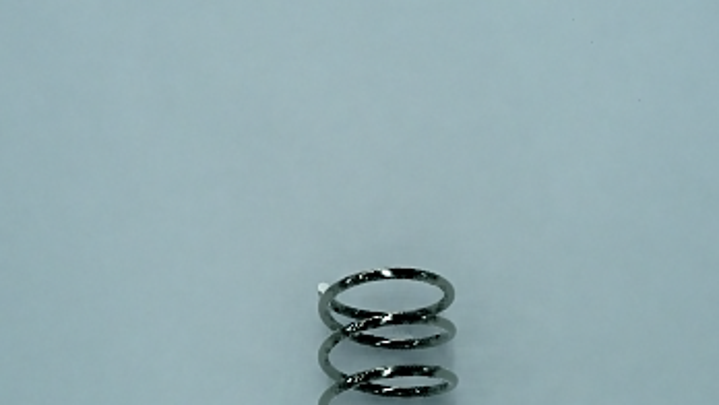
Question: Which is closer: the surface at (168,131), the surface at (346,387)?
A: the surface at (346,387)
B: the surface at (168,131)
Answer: A: the surface at (346,387)

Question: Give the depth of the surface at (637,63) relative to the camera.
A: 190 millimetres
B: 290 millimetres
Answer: A: 190 millimetres

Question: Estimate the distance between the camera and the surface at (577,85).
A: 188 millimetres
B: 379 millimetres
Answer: A: 188 millimetres

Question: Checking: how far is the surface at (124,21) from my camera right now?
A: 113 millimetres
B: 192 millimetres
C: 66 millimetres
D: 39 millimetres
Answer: B: 192 millimetres

